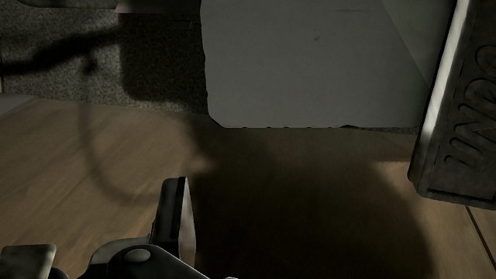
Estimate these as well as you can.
How far are the gripper fingertips from the spot at (478, 187)? Tell me briefly. Roughly 0.194 m.
right shift needed to reach the spot at (373, 98)? Write 1 for yes and 0 for no. 1
In the left-right direction, how far is the spot at (442, 160) from the fingers? Tell me briefly. Roughly 0.084 m right.
What's the forward offset of the spot at (442, 160) from the fingertips along the tool axis? Tell me briefly. Roughly 0.149 m.
How far does the TCP still need to travel forward to reach the level of the spot at (373, 98)? Tell me briefly. Estimated 0.181 m.
